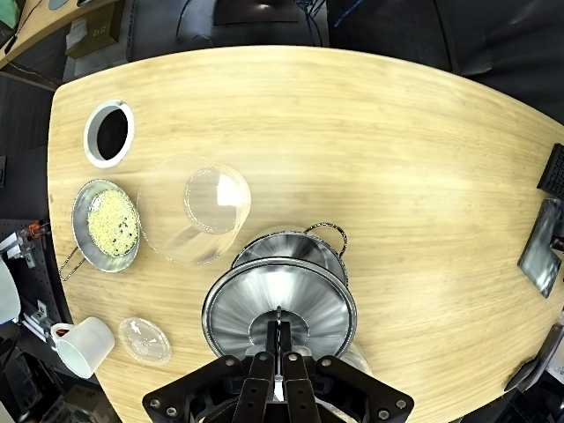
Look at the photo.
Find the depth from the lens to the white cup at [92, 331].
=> roughly 10.2 in
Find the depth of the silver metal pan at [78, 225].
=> roughly 10.0 in
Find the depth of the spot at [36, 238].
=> roughly 13.1 in
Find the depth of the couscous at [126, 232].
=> roughly 10.6 in
